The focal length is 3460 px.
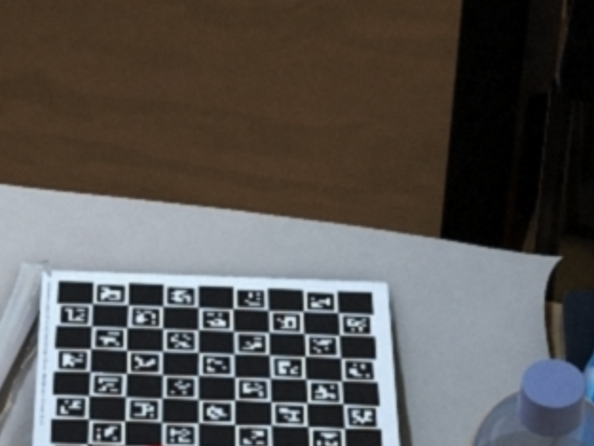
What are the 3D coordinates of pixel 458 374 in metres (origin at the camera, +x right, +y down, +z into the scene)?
(0.091, 0.085, 1.946)

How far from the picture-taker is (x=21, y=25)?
3263mm

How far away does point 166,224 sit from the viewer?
6.651 ft

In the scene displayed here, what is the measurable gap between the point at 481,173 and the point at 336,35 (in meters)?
0.353

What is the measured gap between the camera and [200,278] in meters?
1.983

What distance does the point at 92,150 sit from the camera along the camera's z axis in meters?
3.152

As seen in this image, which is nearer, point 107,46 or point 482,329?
point 482,329

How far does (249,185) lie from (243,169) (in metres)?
0.020

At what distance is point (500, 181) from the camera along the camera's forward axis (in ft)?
9.734

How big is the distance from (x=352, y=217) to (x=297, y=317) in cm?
114.8

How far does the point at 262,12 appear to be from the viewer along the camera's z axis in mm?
3287

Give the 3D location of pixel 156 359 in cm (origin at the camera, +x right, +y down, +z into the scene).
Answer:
(-7.8, 7.6, 192.3)

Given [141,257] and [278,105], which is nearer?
[141,257]

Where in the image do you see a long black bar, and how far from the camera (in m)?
(507,50), 2.855 m

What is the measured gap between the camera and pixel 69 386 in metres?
1.899

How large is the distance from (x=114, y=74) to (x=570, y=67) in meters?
0.847

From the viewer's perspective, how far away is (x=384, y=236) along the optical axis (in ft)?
6.645
